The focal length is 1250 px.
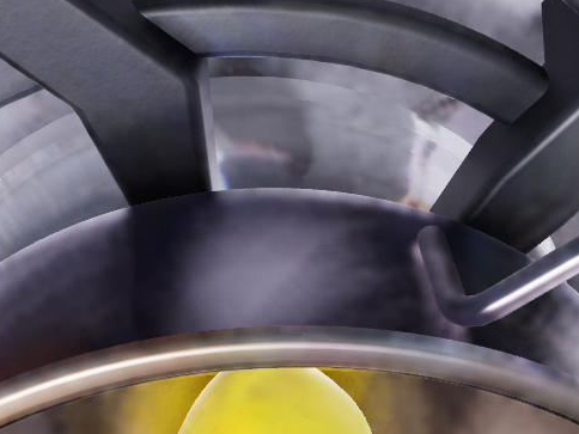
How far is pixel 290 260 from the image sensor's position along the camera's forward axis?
0.100m

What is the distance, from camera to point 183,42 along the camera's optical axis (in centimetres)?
11.6

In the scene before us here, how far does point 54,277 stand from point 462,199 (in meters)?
0.042

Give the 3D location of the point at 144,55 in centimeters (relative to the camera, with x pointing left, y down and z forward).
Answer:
(1.3, -1.4, 11.1)

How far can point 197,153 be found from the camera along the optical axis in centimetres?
11.6

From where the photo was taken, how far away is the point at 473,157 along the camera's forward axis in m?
0.125

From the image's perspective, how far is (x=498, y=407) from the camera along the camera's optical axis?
0.431ft

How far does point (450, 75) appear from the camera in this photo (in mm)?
119

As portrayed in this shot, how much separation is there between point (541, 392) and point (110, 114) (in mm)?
47

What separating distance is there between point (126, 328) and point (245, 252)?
0.041 feet

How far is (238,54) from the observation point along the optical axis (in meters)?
0.117

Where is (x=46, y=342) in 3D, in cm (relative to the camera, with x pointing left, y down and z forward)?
(1.9, 1.0, 9.6)

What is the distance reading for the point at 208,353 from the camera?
86mm

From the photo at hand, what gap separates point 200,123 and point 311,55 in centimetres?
1.2

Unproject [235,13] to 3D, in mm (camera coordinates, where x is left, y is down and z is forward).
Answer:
(5, -18, 115)

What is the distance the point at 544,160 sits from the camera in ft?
0.390
